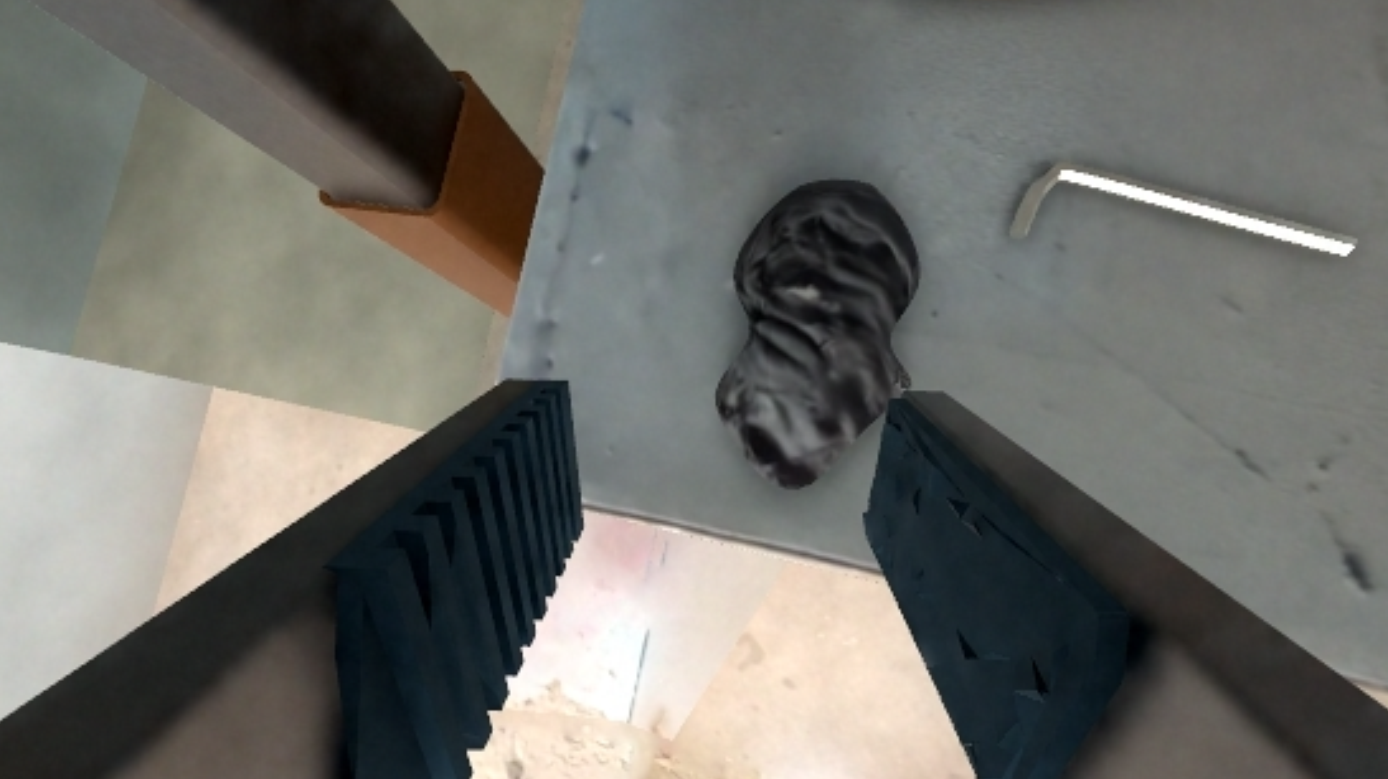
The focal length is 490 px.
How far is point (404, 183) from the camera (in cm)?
40.9
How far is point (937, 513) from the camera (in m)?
0.050
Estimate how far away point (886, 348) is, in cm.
21.1
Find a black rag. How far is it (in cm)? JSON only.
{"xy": [838, 252], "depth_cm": 19.9}
